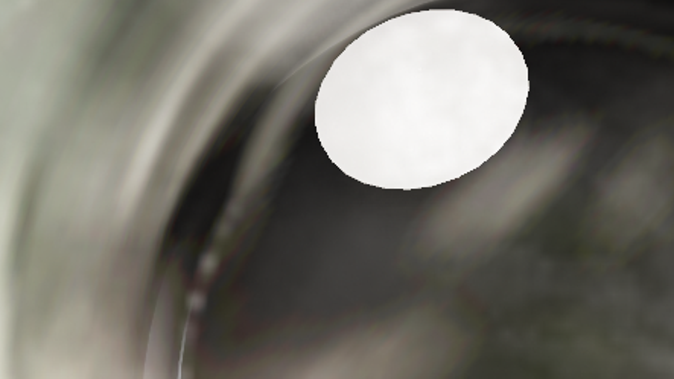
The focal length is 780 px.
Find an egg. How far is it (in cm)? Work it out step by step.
Position in the image: (431, 89)
Edge pixels: (317, 133), (524, 64)
Span in pixels = √((524 − 317)² + (133 − 64)²) = 218 px
Physical span ≈ 5.1 cm
Distance from the camera = focal length × physical span ÷ span in pixels = 780 × 5.1 ÷ 218 = 18.2 cm
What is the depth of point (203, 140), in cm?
19.1
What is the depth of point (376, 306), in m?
0.203
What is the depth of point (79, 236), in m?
0.156
